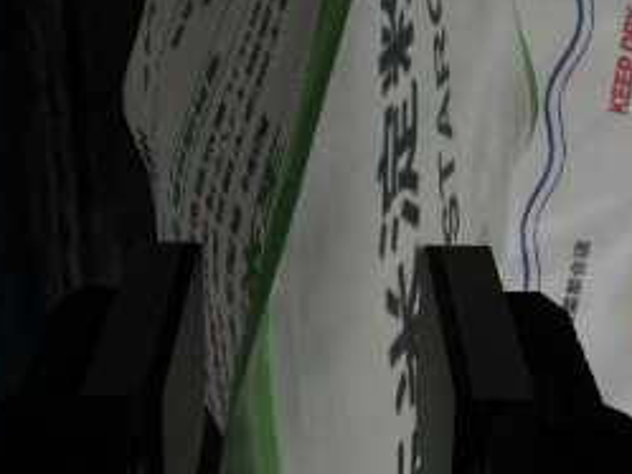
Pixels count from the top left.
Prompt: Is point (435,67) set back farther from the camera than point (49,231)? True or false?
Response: False

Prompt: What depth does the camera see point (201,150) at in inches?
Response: 7.5

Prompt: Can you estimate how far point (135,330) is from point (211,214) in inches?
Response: 2.0

